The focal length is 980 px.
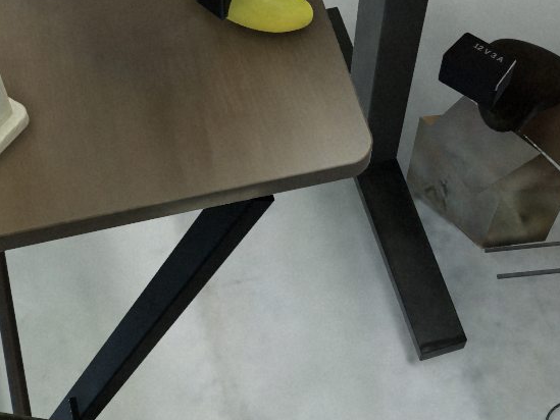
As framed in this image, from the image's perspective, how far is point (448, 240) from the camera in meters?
1.326

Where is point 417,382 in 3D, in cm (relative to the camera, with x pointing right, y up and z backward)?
(17.4, -21.9, -121.9)

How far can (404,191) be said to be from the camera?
1309 millimetres

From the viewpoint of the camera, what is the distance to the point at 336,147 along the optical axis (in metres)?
0.560

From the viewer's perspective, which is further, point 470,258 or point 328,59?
point 470,258

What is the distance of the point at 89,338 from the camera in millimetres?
1252

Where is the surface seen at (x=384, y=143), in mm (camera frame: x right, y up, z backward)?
(135, 86, -1263)

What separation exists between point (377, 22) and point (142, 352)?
0.522 metres

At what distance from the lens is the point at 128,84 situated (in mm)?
581

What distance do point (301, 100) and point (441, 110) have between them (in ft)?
2.933

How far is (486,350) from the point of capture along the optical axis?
124.1 cm

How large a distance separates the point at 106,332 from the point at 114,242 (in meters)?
0.131

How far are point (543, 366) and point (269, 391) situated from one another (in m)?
0.353

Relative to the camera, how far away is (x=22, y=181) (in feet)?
1.793

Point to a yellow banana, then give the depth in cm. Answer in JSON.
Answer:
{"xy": [267, 2], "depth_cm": 57.8}

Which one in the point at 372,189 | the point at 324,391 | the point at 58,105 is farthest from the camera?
the point at 372,189

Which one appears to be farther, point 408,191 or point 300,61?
point 408,191

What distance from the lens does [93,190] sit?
1.786 feet
